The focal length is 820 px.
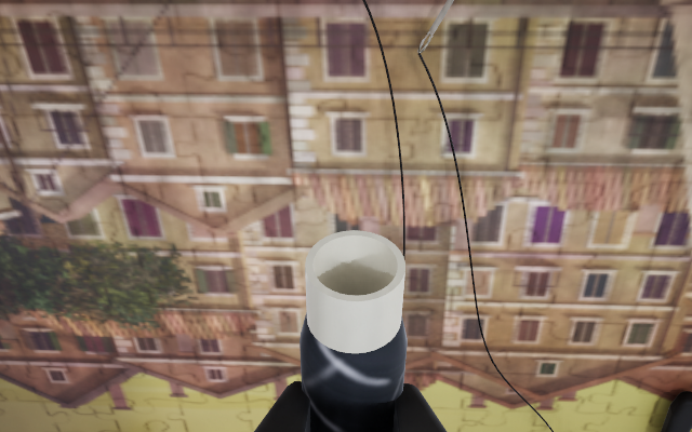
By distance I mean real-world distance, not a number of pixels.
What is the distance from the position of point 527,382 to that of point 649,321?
1.33 inches

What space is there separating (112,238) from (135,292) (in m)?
0.017

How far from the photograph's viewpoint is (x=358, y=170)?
158 millimetres

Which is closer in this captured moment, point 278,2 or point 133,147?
point 278,2

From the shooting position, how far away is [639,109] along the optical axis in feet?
0.475

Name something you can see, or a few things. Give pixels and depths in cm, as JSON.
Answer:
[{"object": "silver sewing needle", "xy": [444, 12], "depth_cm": 13.1}, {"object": "black thread spool", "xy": [361, 270], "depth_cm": 10.2}]

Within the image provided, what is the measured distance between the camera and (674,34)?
0.442 ft

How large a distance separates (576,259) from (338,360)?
0.292 feet

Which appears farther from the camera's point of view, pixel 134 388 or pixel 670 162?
pixel 134 388

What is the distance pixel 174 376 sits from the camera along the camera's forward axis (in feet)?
0.673

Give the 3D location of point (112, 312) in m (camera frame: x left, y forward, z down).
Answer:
(0.054, 0.190, 0.023)

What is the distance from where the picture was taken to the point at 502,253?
6.70 inches

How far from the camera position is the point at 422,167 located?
0.156 metres

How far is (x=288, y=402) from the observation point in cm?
10.3

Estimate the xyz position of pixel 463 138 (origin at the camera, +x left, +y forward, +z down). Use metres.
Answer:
(-0.022, 0.151, -0.014)

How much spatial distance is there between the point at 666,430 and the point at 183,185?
0.433ft

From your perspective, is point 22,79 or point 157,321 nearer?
point 22,79

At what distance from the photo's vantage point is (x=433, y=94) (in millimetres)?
145
